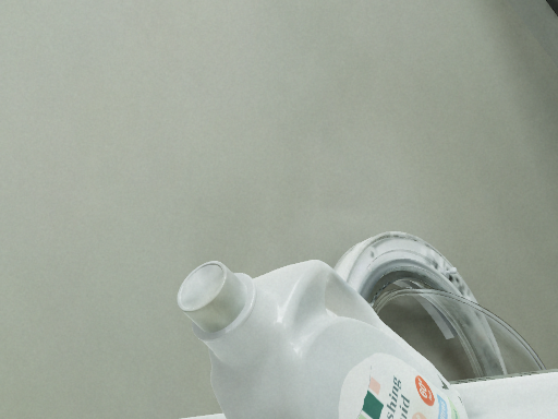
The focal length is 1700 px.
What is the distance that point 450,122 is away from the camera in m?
2.66

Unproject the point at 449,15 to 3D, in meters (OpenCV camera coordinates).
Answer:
(0.273, -0.309, 2.725)

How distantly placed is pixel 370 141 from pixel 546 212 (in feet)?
1.63

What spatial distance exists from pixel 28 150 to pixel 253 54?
466 mm

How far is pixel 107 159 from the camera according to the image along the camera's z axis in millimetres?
2025

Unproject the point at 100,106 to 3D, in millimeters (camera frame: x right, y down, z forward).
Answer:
(-213, -123, 2036)

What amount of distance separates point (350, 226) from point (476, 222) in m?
0.34

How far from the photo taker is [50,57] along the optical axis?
78.17 inches

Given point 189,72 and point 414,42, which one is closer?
point 189,72

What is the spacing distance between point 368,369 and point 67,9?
0.87m

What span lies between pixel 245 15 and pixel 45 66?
1.332 ft

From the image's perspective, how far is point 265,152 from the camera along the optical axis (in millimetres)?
2271

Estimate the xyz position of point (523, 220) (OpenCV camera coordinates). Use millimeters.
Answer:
(399, 19, 2775)

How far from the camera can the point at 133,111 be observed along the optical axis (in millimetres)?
2080

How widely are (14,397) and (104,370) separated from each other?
0.472 ft

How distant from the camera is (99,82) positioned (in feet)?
6.70

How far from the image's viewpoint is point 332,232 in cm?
235.3

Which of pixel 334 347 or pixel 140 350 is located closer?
pixel 334 347

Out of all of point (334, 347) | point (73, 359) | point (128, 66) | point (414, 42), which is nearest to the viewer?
point (334, 347)

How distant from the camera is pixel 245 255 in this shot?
2193 millimetres

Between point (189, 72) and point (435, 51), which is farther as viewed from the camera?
point (435, 51)

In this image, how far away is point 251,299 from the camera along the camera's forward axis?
124.2 centimetres

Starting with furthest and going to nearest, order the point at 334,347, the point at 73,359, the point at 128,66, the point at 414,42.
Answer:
1. the point at 414,42
2. the point at 128,66
3. the point at 73,359
4. the point at 334,347
